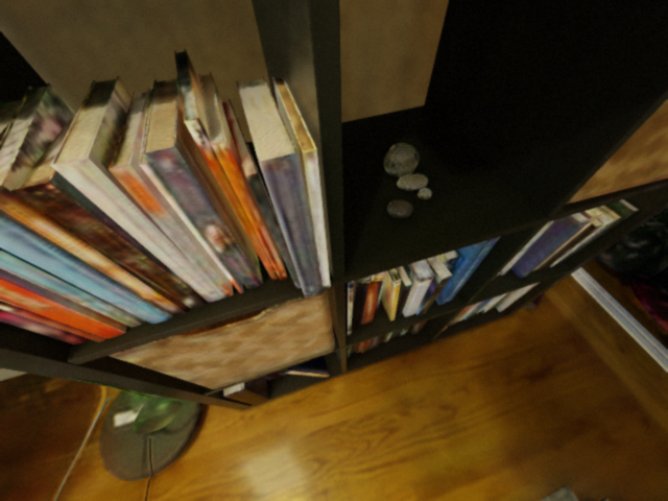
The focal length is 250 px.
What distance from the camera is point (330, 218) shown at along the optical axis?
0.245 m

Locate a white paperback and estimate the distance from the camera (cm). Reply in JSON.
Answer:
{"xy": [104, 126], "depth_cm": 19.2}

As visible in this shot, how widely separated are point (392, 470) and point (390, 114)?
3.375ft

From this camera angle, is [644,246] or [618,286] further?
[618,286]

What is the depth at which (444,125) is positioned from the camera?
0.557 m

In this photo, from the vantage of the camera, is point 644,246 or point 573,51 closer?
point 573,51

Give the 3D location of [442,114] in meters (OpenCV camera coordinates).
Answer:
(0.239, -0.302, 0.560)

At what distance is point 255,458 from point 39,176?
978 millimetres

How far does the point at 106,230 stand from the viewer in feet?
0.667

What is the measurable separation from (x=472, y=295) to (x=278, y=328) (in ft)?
1.603

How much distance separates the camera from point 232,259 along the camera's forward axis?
0.287m

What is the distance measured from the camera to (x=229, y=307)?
0.332 meters

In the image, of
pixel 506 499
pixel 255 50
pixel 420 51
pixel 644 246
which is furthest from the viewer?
pixel 644 246

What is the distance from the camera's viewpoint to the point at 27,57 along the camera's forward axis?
1.229 feet

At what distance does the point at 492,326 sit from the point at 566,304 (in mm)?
350

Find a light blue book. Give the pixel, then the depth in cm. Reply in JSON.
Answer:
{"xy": [23, 240], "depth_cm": 18.6}

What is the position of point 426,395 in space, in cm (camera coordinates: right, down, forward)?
(33.0, 51.7, 90.4)

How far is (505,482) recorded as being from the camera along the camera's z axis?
2.507 feet

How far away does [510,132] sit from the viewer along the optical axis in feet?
1.363
